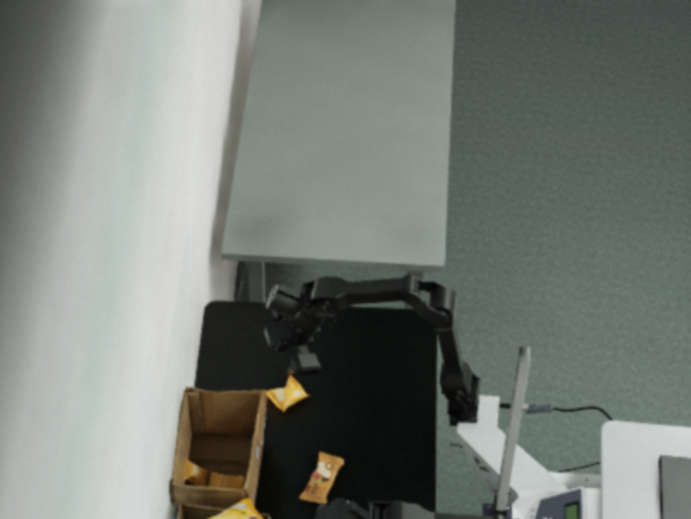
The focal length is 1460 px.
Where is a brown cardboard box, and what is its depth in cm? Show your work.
Location: (226, 416)
Edges: (175, 449), (260, 456)
Size in pixels = √((260 − 175)² + (456 − 449)²) = 85 px
Real size ≈ 19.4 cm
Depth = focal length × real size / size in pixels = 1460 × 19.4 / 85 = 333.2 cm
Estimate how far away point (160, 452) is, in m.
3.083
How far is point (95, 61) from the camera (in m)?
2.155
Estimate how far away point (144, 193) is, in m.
2.696
